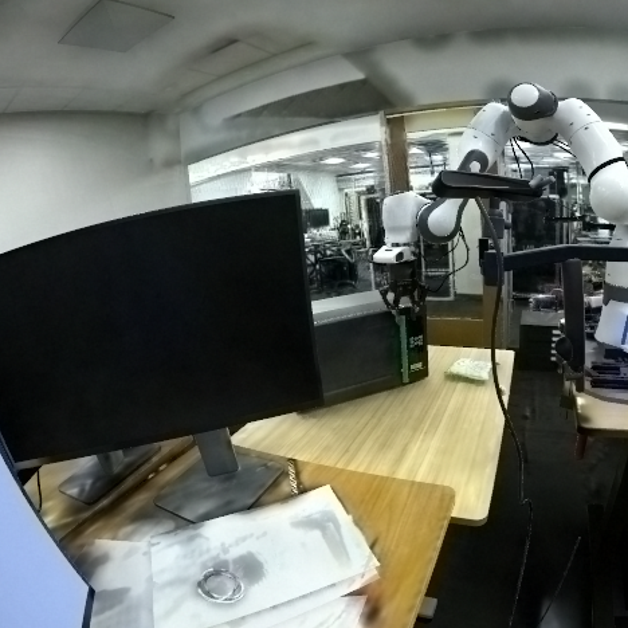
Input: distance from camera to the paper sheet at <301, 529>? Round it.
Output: 22 inches
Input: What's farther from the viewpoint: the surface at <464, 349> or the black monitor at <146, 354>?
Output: the surface at <464, 349>
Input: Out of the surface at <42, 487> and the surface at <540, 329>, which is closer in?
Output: the surface at <42, 487>
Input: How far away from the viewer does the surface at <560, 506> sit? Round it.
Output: 50 inches
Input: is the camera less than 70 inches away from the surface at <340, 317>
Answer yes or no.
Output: yes
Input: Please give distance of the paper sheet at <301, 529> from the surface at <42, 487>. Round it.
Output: 26 inches
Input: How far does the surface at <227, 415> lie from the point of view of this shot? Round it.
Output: 24 inches
